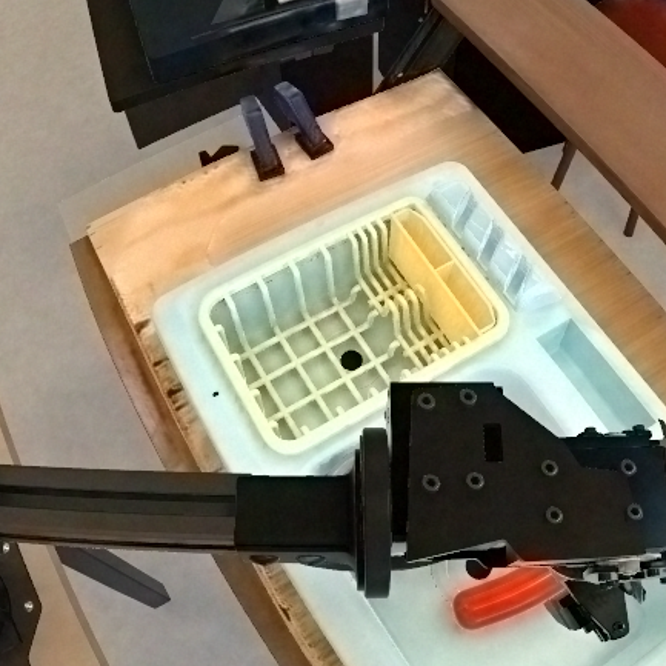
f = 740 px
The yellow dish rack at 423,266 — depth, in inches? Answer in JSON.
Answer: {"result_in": 19.9}
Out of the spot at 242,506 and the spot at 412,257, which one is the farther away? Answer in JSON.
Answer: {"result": "spot at 412,257"}
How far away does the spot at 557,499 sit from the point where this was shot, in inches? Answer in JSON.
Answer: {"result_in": 7.5}
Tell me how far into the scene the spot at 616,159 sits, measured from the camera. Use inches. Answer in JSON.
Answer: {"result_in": 21.0}
